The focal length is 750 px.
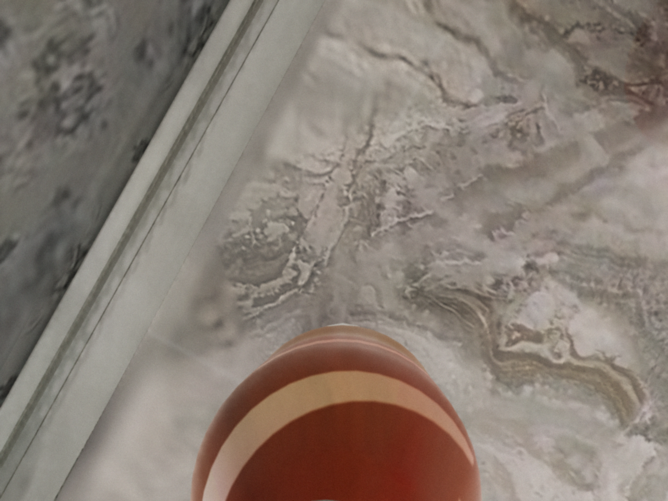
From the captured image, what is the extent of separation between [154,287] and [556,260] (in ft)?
0.538

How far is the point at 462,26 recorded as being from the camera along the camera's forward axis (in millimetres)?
269

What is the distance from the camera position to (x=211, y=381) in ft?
0.863

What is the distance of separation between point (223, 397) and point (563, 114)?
156 mm

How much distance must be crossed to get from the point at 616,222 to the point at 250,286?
5.12 inches

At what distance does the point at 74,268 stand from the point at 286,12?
144 mm

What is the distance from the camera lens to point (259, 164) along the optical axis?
0.269 m

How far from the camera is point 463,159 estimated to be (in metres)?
0.265

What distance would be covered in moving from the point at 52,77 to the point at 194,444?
131 mm

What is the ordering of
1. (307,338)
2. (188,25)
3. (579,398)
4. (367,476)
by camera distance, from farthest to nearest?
1. (188,25)
2. (579,398)
3. (307,338)
4. (367,476)

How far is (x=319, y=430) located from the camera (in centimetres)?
11.6

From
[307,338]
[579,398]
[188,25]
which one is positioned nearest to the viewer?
[307,338]

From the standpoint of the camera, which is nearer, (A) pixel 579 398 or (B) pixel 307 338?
(B) pixel 307 338

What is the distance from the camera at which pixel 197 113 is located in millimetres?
330

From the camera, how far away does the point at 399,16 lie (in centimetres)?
27.1

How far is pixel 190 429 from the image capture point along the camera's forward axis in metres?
0.262

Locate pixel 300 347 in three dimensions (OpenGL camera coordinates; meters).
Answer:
(-0.007, -0.021, -0.160)

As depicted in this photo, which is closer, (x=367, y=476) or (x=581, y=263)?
(x=367, y=476)

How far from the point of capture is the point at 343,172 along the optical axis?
267 millimetres

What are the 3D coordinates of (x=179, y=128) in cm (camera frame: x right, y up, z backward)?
(-6.6, 5.3, -32.2)

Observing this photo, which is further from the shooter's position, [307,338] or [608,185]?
[608,185]

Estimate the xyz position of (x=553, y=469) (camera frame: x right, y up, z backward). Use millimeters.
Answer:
(75, -74, -254)

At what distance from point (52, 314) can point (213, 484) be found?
22.9 centimetres
